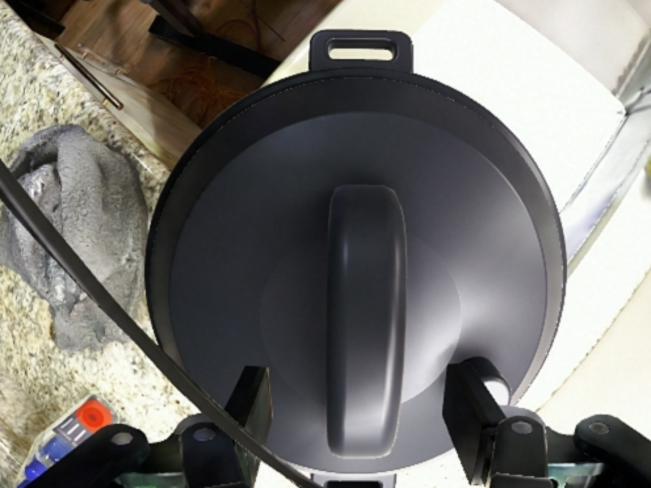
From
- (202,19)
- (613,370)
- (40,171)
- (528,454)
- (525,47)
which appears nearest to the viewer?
(528,454)

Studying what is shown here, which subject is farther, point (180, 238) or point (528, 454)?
point (180, 238)

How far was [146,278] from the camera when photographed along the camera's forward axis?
239mm

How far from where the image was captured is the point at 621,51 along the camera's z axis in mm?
568

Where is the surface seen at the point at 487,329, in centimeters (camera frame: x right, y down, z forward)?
(8.3, 4.5, 18.7)

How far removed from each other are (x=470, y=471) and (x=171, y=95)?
4.727 ft

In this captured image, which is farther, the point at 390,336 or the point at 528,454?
the point at 390,336

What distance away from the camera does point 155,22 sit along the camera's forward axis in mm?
1139

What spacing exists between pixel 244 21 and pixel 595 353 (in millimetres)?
1385

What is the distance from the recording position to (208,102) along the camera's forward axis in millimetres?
1257

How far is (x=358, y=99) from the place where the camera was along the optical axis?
0.624 feet

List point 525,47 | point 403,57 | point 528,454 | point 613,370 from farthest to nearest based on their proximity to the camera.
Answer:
point 525,47
point 613,370
point 403,57
point 528,454

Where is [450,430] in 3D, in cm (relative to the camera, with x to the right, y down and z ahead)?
(3.9, 6.0, 11.0)

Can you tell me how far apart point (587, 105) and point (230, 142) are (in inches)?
24.92

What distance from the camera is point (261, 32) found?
3.981 feet

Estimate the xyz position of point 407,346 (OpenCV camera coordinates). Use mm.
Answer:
(40, 51, 187)

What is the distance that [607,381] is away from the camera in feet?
1.24

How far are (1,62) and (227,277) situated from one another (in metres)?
0.61

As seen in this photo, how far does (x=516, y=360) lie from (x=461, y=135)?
126mm

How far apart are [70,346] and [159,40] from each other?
47.94 inches

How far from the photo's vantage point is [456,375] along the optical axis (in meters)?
0.11

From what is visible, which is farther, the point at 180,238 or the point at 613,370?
the point at 613,370

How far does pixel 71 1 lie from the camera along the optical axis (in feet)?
4.01
